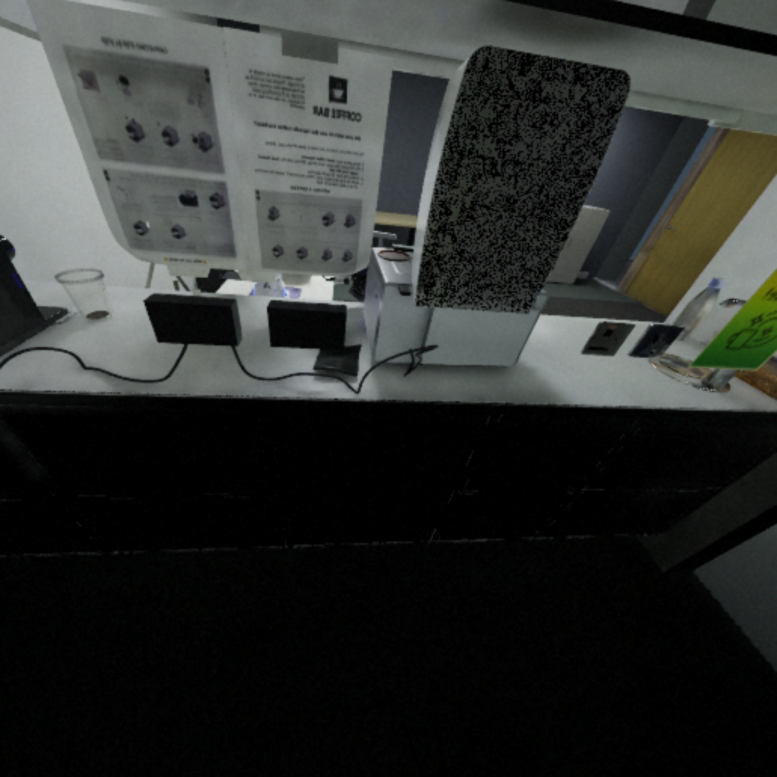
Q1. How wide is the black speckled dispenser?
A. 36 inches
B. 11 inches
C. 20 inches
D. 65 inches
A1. B

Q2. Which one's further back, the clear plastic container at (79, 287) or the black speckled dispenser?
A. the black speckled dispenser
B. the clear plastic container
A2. B

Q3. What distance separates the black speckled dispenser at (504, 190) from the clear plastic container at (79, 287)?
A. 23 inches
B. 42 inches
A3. B

